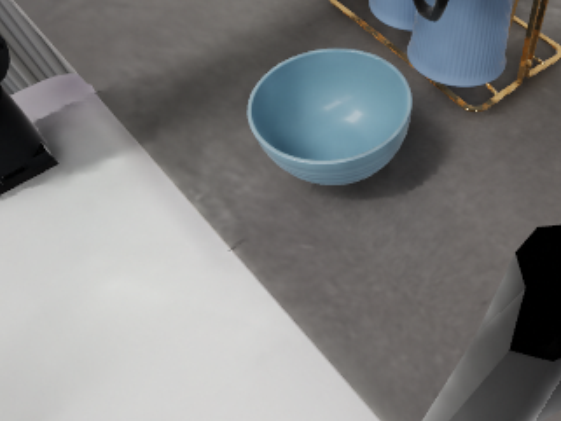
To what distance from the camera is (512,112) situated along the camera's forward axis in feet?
1.324

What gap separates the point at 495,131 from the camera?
15.58 inches

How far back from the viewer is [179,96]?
1.637 ft

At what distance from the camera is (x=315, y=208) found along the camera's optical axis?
0.393 meters

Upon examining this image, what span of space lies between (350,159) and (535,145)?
0.169m

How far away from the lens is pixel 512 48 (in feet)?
1.476

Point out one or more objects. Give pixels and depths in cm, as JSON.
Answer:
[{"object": "blue bowl", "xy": [322, 130], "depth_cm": 43.1}, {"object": "gold wire cup rack", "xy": [532, 30], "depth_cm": 37.0}]

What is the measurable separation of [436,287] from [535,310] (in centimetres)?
33.0

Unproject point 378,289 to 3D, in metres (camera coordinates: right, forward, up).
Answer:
(0.070, 0.342, -0.055)

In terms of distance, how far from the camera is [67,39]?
58.1 cm

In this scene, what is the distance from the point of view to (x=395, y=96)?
1.280ft

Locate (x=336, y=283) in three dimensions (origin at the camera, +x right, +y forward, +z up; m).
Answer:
(0.042, 0.352, -0.052)

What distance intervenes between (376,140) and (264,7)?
232 millimetres

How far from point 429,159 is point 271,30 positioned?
231mm

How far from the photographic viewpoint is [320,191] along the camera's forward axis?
0.402 m
